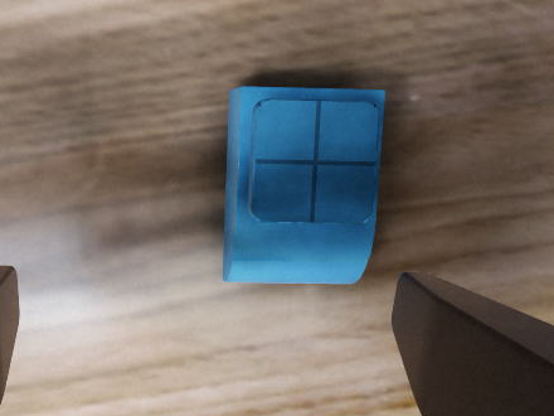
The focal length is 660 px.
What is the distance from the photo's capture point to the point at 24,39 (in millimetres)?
151

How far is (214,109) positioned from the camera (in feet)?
0.533

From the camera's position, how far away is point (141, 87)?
158 mm

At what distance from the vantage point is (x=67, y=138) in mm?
156

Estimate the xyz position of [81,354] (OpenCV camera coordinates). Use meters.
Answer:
(-0.050, 0.038, 0.164)

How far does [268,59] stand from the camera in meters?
0.164

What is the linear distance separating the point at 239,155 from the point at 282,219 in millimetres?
17

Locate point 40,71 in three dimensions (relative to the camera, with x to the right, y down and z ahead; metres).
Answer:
(-0.057, -0.033, 0.152)

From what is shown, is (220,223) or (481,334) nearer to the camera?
(481,334)

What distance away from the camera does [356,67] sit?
16.8cm

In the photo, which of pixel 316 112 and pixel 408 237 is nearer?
pixel 316 112

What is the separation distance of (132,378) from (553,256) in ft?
0.372

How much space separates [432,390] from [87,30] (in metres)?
0.110

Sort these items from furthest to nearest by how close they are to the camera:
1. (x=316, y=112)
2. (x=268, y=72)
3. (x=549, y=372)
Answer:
(x=268, y=72)
(x=316, y=112)
(x=549, y=372)

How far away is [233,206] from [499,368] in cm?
7.8

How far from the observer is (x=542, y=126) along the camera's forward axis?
180mm

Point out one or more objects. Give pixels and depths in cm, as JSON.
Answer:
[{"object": "blue toy building block", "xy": [312, 237], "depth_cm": 15.2}]

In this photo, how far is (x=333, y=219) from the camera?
0.484 ft
